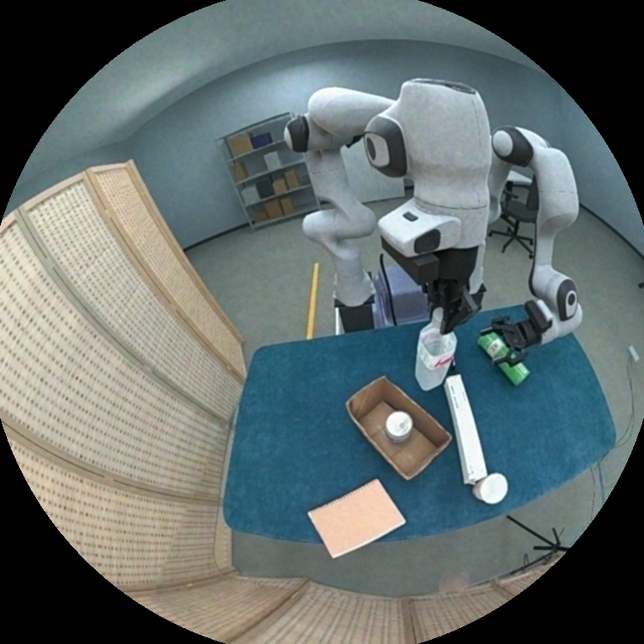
[INFO] the plastic bottle seen at x=435, y=352 range from camera: 14.3 inches.
[INFO] the white paper cup seen at x=487, y=488 depth from viewpoint: 15.0 inches.
[INFO] the long white box seen at x=474, y=454 depth: 17.0 inches.
[INFO] lens-to-cardboard box seen at x=373, y=405 distance: 24.6 inches.
[INFO] closest between the spot at pixel x=210, y=351 and the spot at pixel x=569, y=353: The spot at pixel x=569, y=353.
[INFO] the tan spiral notebook seen at x=342, y=535 z distance from camera: 16.0 inches.
